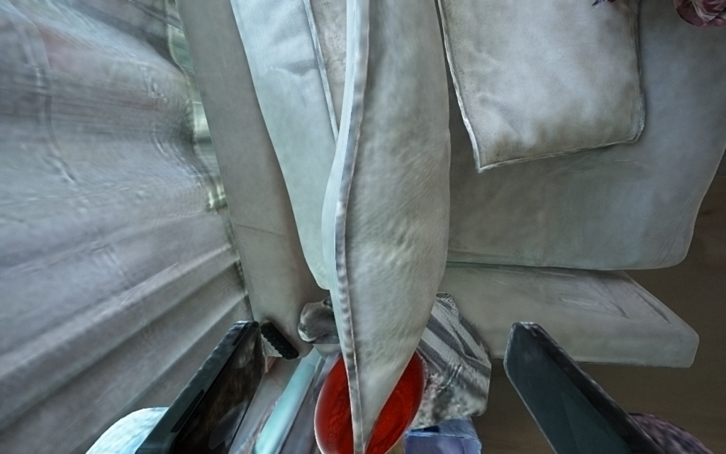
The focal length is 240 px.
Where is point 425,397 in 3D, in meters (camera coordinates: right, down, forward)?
(0.127, 0.344, 0.477)

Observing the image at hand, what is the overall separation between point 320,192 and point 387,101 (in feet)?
0.701

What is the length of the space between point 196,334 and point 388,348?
0.369 metres

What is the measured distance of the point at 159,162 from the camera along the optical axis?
38.6 cm

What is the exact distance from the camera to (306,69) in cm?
27.6

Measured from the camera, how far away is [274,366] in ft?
1.886

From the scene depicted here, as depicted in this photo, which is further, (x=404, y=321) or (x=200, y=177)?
(x=200, y=177)

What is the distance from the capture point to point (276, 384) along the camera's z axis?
0.566m

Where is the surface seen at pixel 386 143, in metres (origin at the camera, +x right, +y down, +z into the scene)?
(0.014, -0.050, 0.143)

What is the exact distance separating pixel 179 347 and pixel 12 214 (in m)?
0.243

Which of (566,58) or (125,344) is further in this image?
(566,58)

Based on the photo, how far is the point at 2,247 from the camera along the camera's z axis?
0.708 feet

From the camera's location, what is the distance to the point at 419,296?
192 mm

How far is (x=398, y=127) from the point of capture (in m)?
0.144

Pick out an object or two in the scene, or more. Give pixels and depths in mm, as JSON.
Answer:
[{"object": "upright pillow", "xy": [401, 220], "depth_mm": 162}]

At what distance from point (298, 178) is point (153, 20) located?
342 millimetres

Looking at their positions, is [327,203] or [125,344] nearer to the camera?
[327,203]

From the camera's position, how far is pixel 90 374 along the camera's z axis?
269mm
